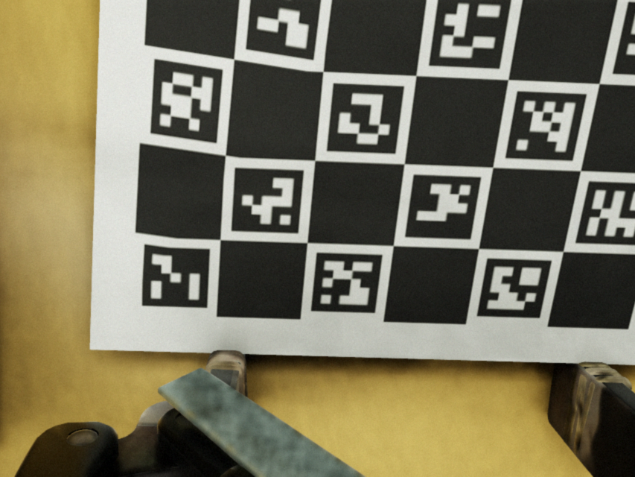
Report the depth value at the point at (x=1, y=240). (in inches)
That's 5.5 inches.
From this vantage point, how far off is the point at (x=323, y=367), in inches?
Roughly 6.1 inches from the viewpoint.
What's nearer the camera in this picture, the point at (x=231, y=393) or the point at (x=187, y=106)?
The point at (x=231, y=393) is nearer the lens.
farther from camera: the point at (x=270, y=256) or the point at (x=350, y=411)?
I'd go with the point at (x=350, y=411).
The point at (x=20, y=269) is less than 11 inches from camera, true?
yes
